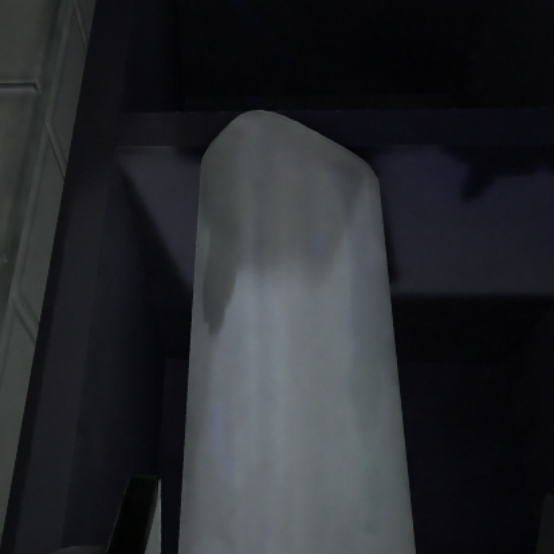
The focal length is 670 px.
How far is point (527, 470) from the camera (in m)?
0.402
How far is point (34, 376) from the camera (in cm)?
22.8
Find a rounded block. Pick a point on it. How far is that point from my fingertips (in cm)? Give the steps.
Where the fingertips would meet: pixel (339, 493), depth ≈ 16.4 cm
Rounded block: pixel (338, 503), depth ≈ 19.2 cm
Ahead = object depth - fingertip depth = 19.2 - 16.4 = 2.8 cm
Right of the fingertips ≈ 0.6 cm
Down from the fingertips ≈ 1.0 cm
Distance = sqrt(ahead^2 + right^2 + down^2) = sqrt(2.8^2 + 0.6^2 + 1.0^2) = 3.0 cm
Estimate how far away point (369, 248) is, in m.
0.248
